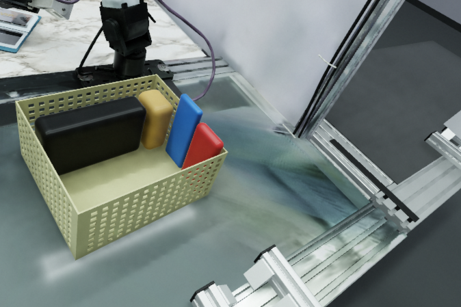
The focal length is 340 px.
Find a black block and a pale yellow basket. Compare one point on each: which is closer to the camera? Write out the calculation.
Black block: pixel (124, 124), depth ≈ 52.6 cm
Pale yellow basket: pixel (98, 216), depth ≈ 40.1 cm
Compare the depths: 40.1 < 52.6
Closer: pale yellow basket
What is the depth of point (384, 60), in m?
1.254
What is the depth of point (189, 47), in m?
0.925
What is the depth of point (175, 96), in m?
0.572
